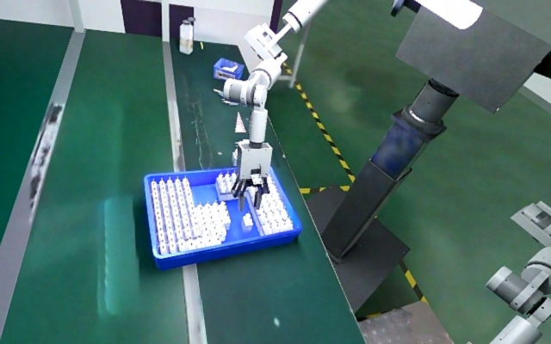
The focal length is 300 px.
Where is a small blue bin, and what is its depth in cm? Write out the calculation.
Pixel: (219, 74)
Edge pixels: (213, 66), (241, 75)
Size in pixels = sqrt((241 - 213)**2 + (75 - 66)**2) = 29 px
True size ~ 15.9 cm
Depth = focal length * true size / size in pixels = 300 * 15.9 / 29 = 164.5 cm
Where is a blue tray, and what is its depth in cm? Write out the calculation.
Pixel: (202, 257)
Edge pixels: (155, 266), (293, 238)
Size in pixels = sqrt((293 - 155)**2 + (266 - 238)**2) = 141 px
True size ~ 43.0 cm
Depth = focal length * true size / size in pixels = 300 * 43.0 / 141 = 91.5 cm
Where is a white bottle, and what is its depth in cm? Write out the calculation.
Pixel: (184, 36)
Edge pixels: (186, 26), (186, 54)
Size in pixels = 54 - 26 = 28 px
True size ~ 15.1 cm
Depth = focal length * true size / size in pixels = 300 * 15.1 / 28 = 161.8 cm
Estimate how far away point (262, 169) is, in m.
0.877
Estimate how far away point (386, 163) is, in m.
1.102
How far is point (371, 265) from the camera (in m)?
1.519
